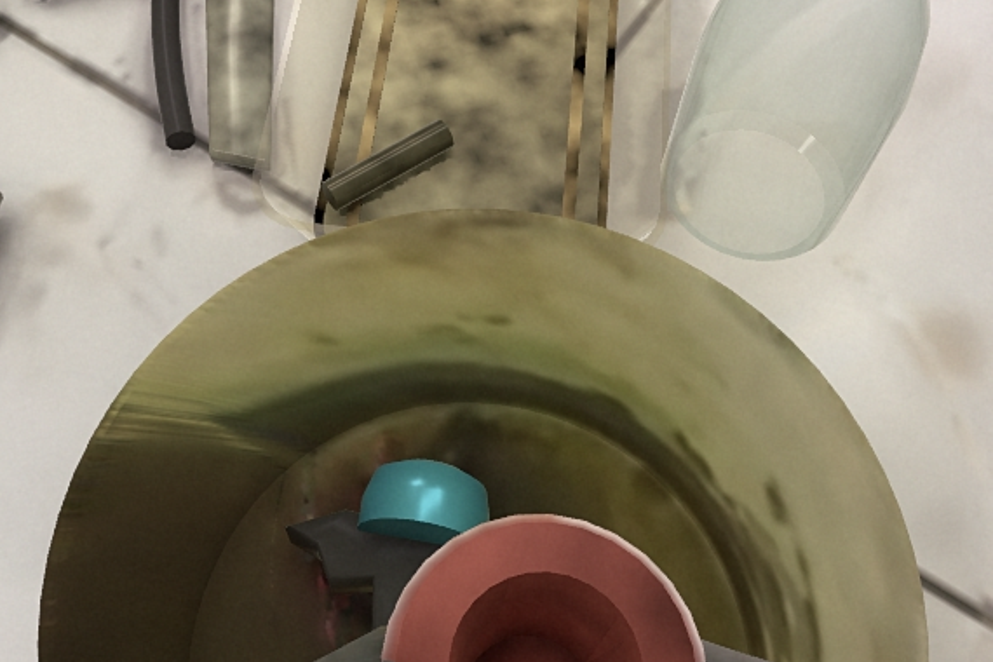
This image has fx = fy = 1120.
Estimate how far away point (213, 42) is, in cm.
37.9
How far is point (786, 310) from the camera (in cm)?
33.8
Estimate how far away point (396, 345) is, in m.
0.29
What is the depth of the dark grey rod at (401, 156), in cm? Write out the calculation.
Real span ≈ 4.5 cm
Opposite edges: (326, 198), (449, 131)
Span in the image = √((449 − 326)² + (198 − 131)²) = 140 px
Distance from the camera = focal length × real span ÷ span in the image = 1120 × 4.5 ÷ 140 = 36.0 cm
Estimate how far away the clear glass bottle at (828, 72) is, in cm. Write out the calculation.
Real span ≈ 5.6 cm
Opposite edges: (700, 33), (909, 97)
Span in the image = √((909 − 700)² + (97 − 33)²) = 219 px
Distance from the camera = focal length × real span ÷ span in the image = 1120 × 5.6 ÷ 219 = 28.6 cm
